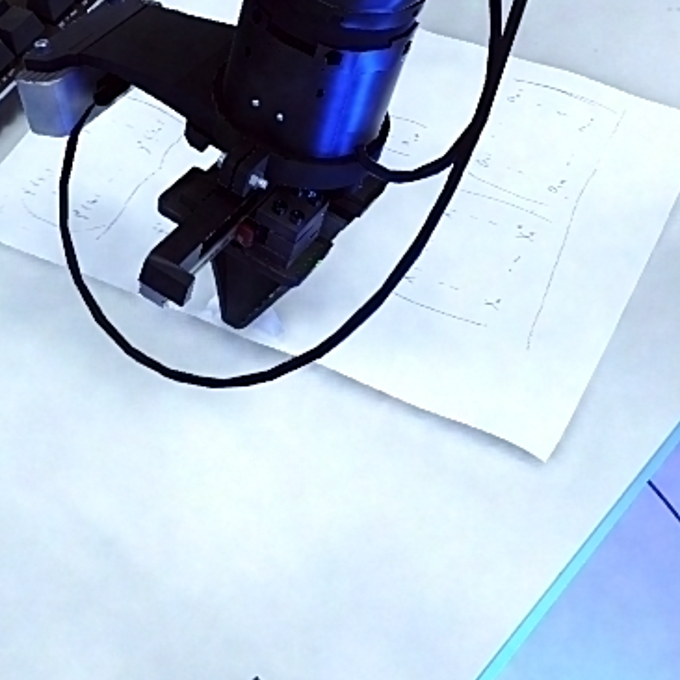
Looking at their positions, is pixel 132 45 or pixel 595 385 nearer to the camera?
pixel 132 45

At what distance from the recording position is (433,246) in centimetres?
52.2

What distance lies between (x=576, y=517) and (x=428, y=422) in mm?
69

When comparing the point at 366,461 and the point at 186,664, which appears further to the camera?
the point at 366,461

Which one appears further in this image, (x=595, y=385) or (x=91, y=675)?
(x=595, y=385)

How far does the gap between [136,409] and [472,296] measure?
15.1 cm

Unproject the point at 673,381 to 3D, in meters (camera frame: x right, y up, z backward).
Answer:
(0.134, -0.017, -0.479)

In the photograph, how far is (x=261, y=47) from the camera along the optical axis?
0.373 m

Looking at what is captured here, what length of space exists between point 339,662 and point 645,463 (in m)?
0.143

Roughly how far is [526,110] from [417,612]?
0.870ft

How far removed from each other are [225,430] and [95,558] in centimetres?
7.4

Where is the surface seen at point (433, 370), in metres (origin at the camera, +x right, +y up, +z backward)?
(0.038, -0.013, -0.478)

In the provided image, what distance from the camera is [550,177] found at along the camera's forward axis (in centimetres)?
54.9

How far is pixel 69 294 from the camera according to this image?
0.514m

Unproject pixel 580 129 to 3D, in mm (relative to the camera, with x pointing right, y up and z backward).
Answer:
(113, 99, -564)

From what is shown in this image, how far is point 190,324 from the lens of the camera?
50.3cm

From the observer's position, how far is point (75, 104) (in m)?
0.421

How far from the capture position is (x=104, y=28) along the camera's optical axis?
0.431m

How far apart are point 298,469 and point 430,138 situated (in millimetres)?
192

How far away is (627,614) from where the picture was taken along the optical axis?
3.944 ft

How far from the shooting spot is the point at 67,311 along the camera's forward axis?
1.669ft
